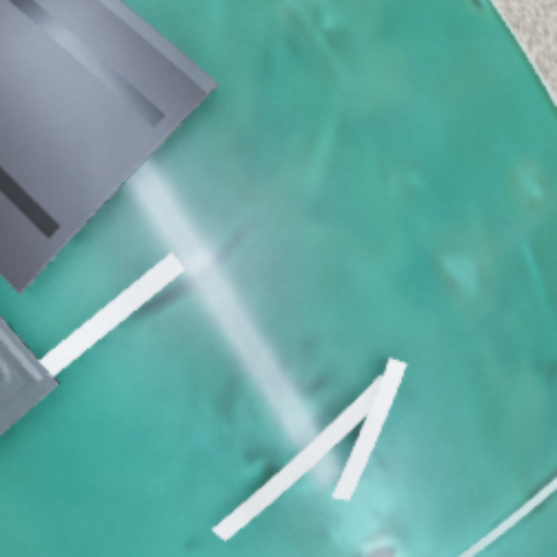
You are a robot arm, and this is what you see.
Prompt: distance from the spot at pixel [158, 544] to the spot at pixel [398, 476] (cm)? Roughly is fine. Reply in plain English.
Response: I'd say 7 cm.

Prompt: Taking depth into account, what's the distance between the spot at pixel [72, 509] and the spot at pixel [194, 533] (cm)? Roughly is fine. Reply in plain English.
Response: Just about 3 cm.

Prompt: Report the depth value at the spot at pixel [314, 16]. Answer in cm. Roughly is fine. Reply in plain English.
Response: 13 cm from the camera.

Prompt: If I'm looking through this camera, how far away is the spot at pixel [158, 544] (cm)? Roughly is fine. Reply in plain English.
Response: Close to 13 cm.

